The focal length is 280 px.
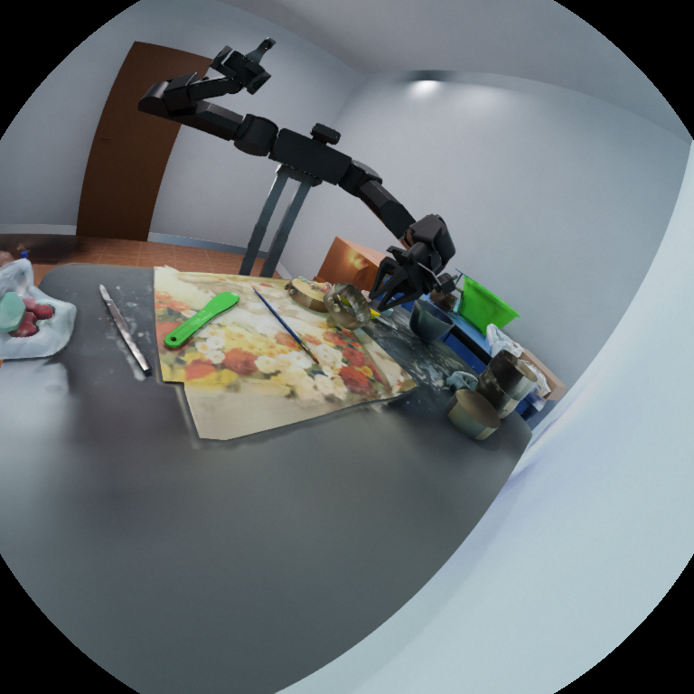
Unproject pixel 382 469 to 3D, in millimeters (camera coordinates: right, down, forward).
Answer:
(36, 123, 260)

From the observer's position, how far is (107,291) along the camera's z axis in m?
0.26

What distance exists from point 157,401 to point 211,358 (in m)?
0.08

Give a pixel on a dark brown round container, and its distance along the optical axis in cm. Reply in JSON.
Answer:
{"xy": [496, 382], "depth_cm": 47.4}

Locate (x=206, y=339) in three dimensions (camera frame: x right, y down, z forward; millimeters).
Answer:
(-160, -9, 290)

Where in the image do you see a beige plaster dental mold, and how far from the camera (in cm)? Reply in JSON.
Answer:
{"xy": [303, 292], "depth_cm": 46.7}

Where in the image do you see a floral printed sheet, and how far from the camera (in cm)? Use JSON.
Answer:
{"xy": [257, 368], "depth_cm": 29.5}

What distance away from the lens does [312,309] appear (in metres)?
0.48

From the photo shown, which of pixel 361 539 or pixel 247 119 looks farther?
pixel 247 119

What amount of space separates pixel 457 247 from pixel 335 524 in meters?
1.72

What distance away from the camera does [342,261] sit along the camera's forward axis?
152.5 centimetres

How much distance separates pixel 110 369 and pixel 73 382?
0.133 ft

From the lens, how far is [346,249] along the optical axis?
1.50 m

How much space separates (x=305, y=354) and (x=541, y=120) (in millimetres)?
2021

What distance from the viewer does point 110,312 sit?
0.23 m

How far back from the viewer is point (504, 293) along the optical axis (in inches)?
53.64

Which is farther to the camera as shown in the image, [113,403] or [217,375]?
[217,375]

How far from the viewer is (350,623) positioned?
122 mm

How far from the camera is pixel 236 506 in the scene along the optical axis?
0.542 ft

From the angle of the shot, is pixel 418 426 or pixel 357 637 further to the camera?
pixel 418 426

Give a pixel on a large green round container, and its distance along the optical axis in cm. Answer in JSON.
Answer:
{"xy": [486, 303], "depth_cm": 103.4}
